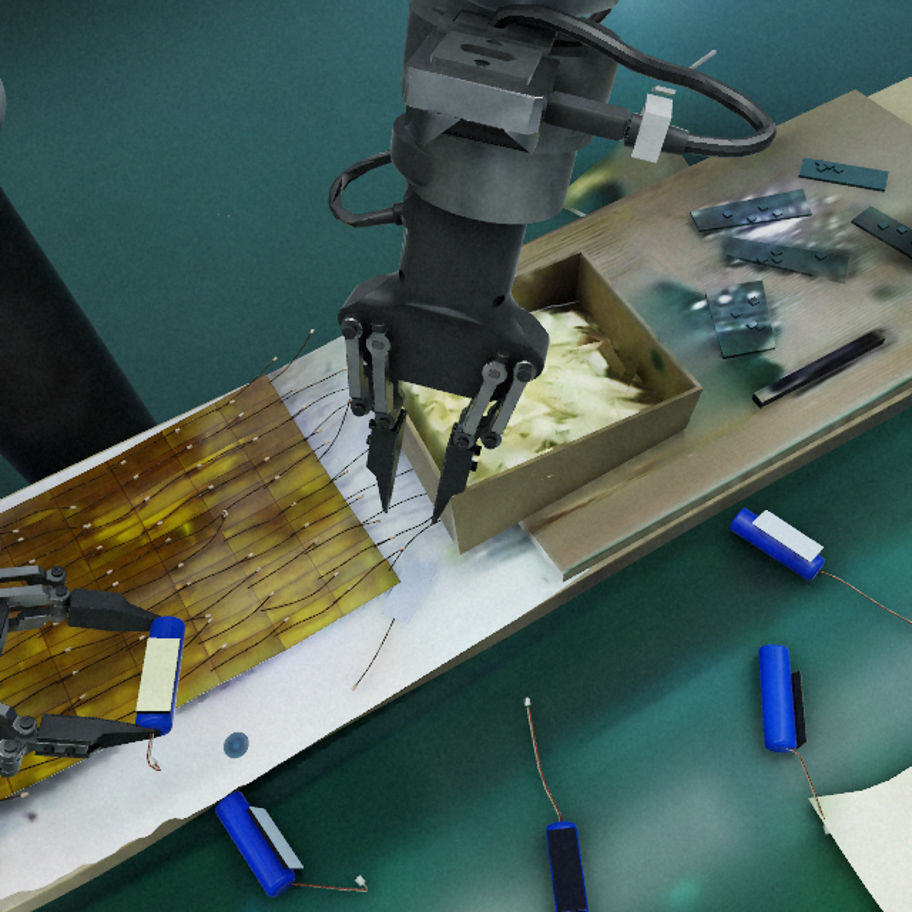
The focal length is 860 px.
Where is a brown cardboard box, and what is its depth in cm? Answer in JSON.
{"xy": [510, 490], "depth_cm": 59.2}
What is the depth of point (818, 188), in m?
0.788
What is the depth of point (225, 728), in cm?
57.4
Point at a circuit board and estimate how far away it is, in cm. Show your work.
Pixel: (790, 207)
Endpoints: (695, 224), (807, 202)
Size in the image = √((807 - 695)² + (224 - 202)²) = 114 px
True size ≈ 10.5 cm
Depth = focal length × true size / size in the image = 860 × 10.5 / 114 = 79.2 cm
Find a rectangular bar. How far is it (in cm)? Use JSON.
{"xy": [787, 385], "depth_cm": 66.1}
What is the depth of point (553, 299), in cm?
70.9
